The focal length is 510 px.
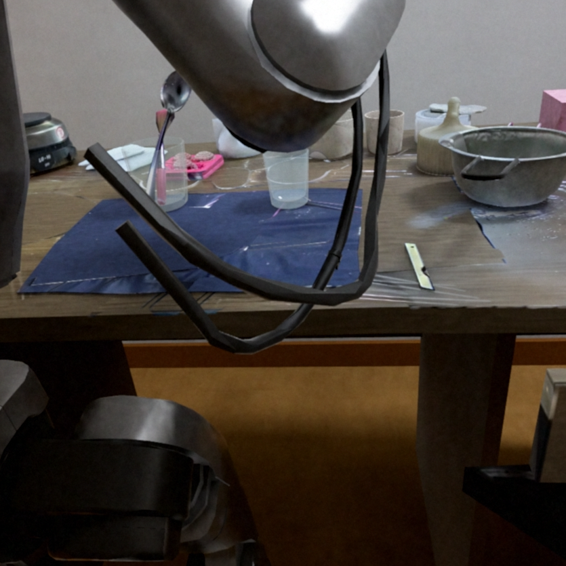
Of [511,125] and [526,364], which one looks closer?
[511,125]

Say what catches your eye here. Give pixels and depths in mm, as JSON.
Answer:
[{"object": "silver spoon", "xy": [176, 94], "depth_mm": 631}, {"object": "metal pot", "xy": [531, 166], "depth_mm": 490}]

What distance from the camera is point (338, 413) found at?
131.7 centimetres

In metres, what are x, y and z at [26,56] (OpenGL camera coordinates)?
(-0.578, 0.511, -1.136)

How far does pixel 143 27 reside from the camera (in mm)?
219

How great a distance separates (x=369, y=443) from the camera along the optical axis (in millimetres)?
1226

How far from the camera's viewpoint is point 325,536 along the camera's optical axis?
40.74 inches

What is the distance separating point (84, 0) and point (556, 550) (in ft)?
4.00

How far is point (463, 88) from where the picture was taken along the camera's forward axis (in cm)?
108.6

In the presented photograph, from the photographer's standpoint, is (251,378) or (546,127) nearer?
(546,127)

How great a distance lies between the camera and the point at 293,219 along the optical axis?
1.830ft

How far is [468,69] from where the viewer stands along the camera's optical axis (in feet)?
3.50

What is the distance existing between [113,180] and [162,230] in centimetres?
1.9

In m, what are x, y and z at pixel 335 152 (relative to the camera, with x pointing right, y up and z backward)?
(0.077, 0.189, -0.737)

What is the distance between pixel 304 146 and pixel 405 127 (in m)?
0.96

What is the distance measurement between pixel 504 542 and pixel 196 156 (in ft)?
2.95

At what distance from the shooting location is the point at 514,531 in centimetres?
101.1
